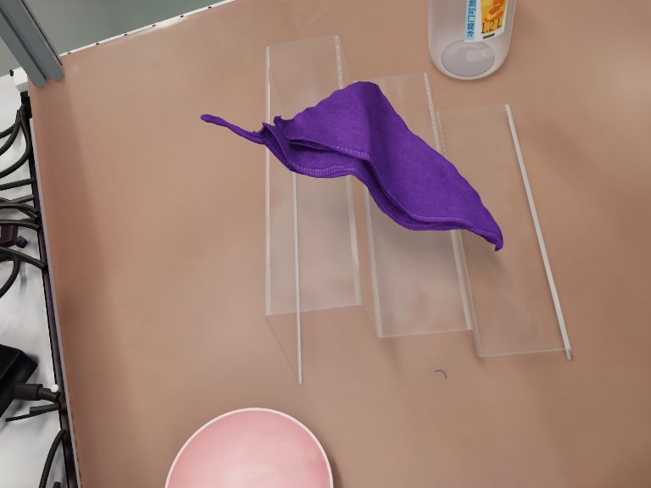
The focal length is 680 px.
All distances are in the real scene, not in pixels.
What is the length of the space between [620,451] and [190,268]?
43.5cm

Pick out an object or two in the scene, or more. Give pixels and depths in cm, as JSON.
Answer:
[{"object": "purple towel", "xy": [325, 144], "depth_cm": 55.6}]

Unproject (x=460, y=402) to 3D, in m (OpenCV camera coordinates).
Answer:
(0.119, 0.140, 0.599)

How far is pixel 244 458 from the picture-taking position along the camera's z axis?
1.918ft

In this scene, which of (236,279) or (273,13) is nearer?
(236,279)

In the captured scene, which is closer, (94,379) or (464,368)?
(464,368)

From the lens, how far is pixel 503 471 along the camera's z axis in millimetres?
564

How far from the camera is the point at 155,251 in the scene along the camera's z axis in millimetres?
723

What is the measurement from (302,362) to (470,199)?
215mm

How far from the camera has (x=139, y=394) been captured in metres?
0.64

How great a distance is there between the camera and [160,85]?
0.85 m

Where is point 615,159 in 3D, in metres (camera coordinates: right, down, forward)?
(0.302, -0.088, 0.710)

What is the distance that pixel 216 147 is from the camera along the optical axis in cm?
78.8

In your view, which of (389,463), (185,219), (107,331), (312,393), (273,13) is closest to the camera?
(389,463)

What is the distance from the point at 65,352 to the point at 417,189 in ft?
1.24

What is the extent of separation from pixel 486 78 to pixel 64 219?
19.95 inches

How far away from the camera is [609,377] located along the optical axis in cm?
59.4

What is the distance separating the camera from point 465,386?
605 millimetres
